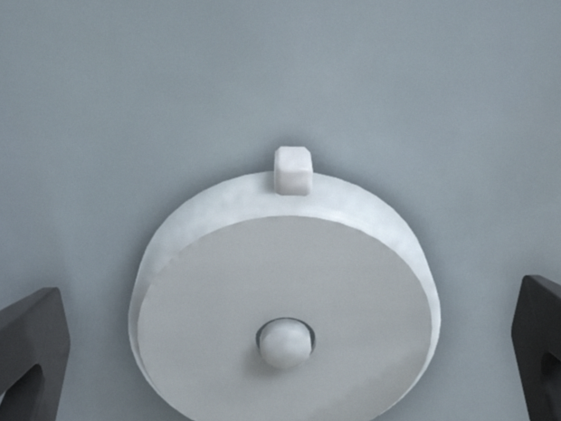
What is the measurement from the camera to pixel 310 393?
5.12 inches

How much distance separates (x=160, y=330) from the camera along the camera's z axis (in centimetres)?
12.2

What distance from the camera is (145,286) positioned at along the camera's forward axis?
0.385 feet

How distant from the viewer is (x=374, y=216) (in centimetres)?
11.4

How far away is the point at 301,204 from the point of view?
111 mm

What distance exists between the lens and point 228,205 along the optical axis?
0.368 ft

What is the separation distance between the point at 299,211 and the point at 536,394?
51 mm

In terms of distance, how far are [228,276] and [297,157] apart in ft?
0.076

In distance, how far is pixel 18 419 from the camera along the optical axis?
0.369ft

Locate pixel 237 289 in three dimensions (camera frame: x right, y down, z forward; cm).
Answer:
(-0.7, 1.3, 11.7)

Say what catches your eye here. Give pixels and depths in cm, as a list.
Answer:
- white tape measure (291,234): 11.2 cm

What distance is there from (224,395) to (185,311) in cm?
2.1

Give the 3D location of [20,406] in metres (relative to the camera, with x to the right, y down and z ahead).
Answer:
(-0.043, 0.033, 0.114)

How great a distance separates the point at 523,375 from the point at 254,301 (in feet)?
0.164

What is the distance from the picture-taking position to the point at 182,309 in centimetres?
11.9
